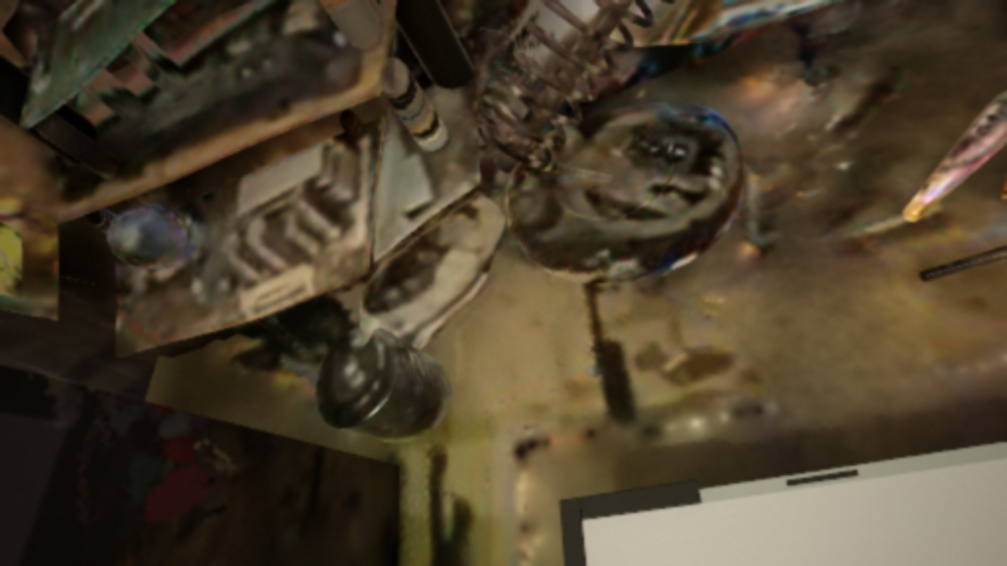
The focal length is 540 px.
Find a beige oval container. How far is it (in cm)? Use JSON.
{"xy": [467, 244], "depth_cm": 23.8}
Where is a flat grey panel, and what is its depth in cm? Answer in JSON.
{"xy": [425, 166], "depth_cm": 20.4}
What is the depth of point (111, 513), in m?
0.135
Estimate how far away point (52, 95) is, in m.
0.174
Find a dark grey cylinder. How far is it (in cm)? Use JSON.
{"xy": [398, 384], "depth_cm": 21.1}
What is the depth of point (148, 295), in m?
0.217
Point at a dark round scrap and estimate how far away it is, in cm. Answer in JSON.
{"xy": [689, 175], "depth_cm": 22.4}
